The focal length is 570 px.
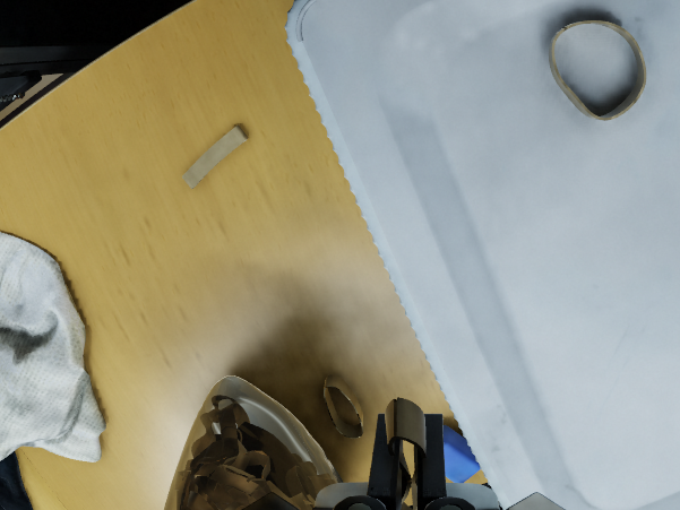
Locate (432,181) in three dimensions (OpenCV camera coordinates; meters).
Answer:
(0.038, -0.030, 0.233)

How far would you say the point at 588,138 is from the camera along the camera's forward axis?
0.219 metres

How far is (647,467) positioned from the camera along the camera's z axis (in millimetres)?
268

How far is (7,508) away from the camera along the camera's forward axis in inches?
21.67

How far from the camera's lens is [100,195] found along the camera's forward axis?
1.408ft

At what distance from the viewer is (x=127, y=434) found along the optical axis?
0.505 m

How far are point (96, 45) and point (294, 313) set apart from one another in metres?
0.352

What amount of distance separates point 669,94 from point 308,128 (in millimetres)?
244

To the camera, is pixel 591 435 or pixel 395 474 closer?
pixel 395 474

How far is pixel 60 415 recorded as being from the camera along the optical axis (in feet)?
1.540

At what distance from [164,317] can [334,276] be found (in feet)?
0.487

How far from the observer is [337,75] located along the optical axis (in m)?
0.222

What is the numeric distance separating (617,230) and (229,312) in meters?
0.305

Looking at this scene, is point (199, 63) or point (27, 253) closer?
point (199, 63)

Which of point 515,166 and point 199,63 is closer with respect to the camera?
point 515,166

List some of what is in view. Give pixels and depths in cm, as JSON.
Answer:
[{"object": "rubber band", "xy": [216, 157], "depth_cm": 40.3}, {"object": "tan rubber bands", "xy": [621, 109], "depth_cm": 20.6}, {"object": "white cloth", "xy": [6, 383], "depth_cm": 44.2}]

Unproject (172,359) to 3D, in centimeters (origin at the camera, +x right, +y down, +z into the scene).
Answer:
(-14.3, 8.7, 46.8)

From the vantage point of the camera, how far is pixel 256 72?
15.07 inches
